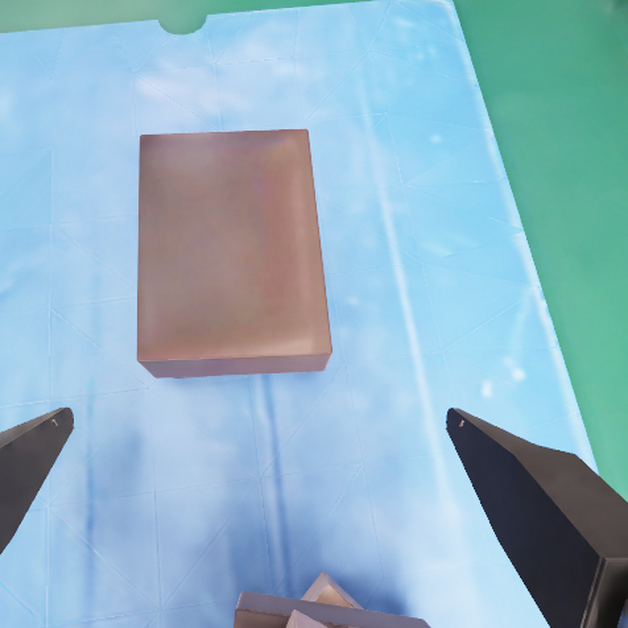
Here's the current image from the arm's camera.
(1) Let me know the length of the sanding sponge seen at (199, 280). In cm, please. Round it. Write numbers in words.
Solution: Eleven centimetres
(2) will need to grip the sanding sponge seen at (199, 280), how wide is it
In cm, please. Round it. Write numbers in words.
Solution: Eight centimetres
